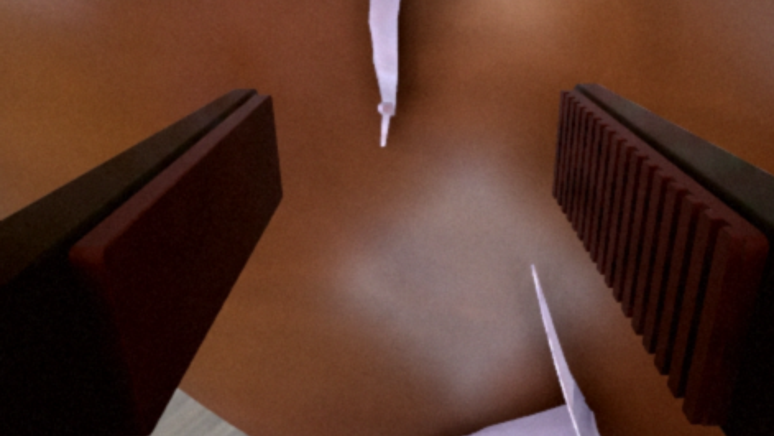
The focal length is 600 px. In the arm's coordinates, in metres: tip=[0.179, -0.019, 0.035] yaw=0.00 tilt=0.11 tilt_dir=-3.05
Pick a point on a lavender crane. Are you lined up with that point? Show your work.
Lavender crane: at (378, 5)
Where the gripper would land: (439, 81)
Gap right in the picture ~ -0.014 m
Gap up in the picture ~ 0.022 m
Picture right, in the arm's axes = (cos(yaw), sin(yaw)) = (cos(0.00), sin(0.00)) = (1.000, 0.000)
Picture up, in the arm's axes = (-sin(yaw), cos(yaw)) = (0.000, 1.000)
Move = gap right * picture right + gap up * picture up = -0.014 * (1.000, 0.000) + 0.022 * (0.000, 1.000) = (-0.014, 0.022) m
Goal = tip + move = (0.179, -0.019) + (-0.014, 0.022) = (0.165, 0.003) m
Length of the move = sqrt((-0.014)**2 + 0.022**2) = 0.026 m
Lined up (within 0.02 m)? 0.026 >= 0.02, so no
